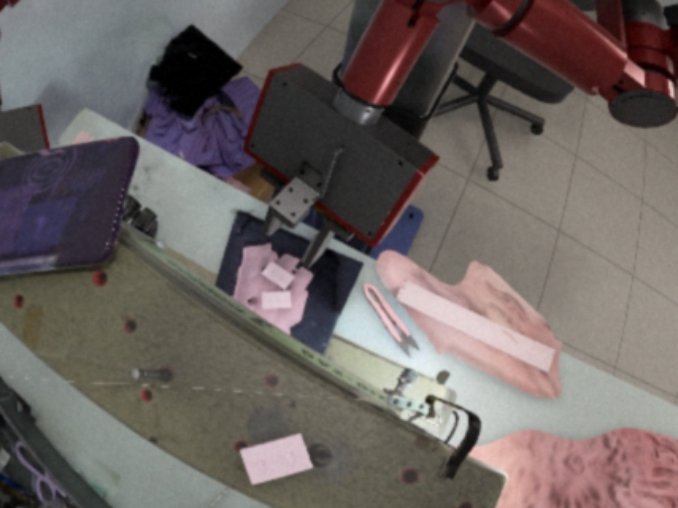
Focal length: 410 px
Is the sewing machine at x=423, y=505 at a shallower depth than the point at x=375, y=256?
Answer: yes
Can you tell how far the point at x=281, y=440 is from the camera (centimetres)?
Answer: 20
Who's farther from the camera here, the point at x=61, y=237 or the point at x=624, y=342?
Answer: point at x=624, y=342
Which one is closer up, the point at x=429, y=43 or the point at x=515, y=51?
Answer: point at x=429, y=43
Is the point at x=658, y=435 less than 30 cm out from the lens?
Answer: no
